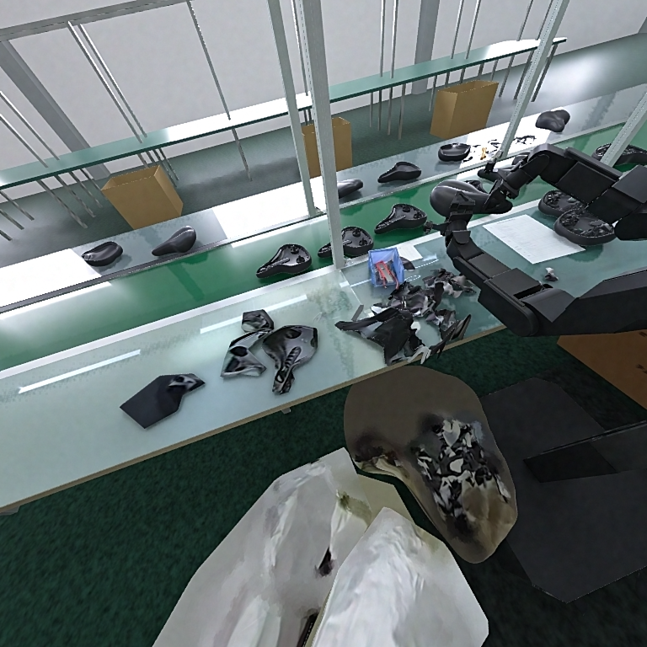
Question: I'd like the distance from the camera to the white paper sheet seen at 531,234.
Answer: 97.5 centimeters

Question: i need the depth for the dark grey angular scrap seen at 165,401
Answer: 71.0 centimeters

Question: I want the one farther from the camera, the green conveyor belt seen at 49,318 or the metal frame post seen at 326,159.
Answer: the green conveyor belt

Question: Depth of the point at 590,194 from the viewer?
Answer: 62.8 centimeters

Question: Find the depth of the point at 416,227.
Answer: 111.0 centimeters

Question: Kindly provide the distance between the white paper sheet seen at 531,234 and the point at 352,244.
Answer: 75.1 centimeters

